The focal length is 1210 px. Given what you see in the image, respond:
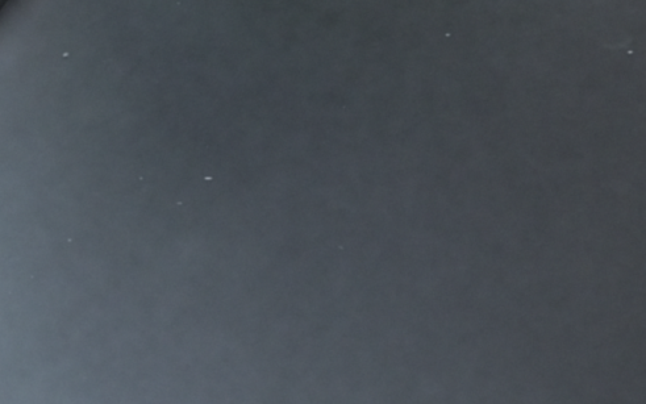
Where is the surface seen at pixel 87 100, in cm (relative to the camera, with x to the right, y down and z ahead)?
(-9.1, -3.9, 47.7)

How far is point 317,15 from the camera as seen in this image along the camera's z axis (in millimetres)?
454

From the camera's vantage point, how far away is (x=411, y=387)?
32.5 centimetres

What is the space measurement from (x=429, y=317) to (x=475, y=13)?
128 millimetres

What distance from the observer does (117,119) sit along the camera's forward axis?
1.512 ft

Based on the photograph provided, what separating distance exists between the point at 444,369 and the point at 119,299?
0.121 metres

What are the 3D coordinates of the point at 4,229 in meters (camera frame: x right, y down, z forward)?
(-0.114, 0.010, 0.444)

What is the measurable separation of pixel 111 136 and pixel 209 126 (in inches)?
1.70

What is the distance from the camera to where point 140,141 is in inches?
17.56

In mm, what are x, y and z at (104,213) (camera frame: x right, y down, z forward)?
(-75, 4, 427)

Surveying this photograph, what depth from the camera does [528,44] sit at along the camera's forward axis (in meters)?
0.396

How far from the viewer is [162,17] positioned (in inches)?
19.49

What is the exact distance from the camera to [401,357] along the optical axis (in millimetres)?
333

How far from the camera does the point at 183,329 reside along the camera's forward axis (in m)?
0.374

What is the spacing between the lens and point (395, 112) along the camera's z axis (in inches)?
15.75
